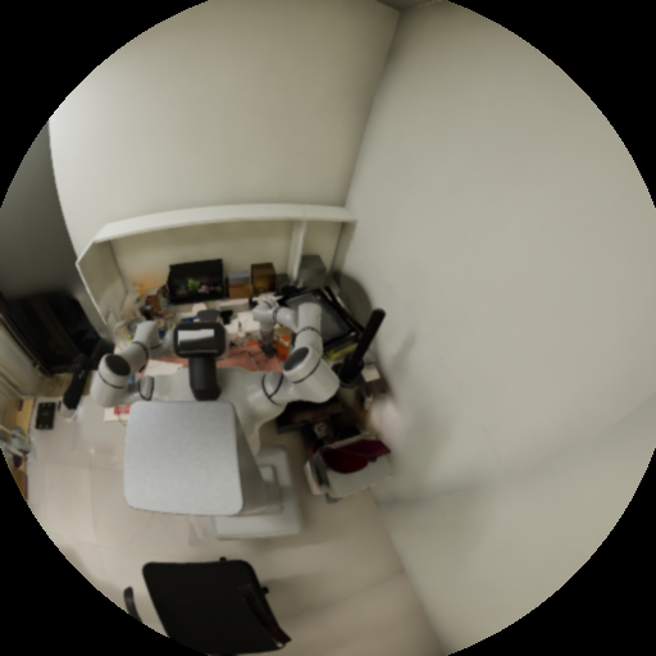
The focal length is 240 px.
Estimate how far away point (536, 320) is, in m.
0.447
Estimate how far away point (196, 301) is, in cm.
117.6
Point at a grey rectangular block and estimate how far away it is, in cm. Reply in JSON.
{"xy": [306, 278], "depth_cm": 137.7}
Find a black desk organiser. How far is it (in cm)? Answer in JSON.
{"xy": [194, 270], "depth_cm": 117.6}
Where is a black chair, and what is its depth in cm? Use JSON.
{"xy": [237, 581], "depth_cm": 56.7}
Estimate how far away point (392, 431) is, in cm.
111.7
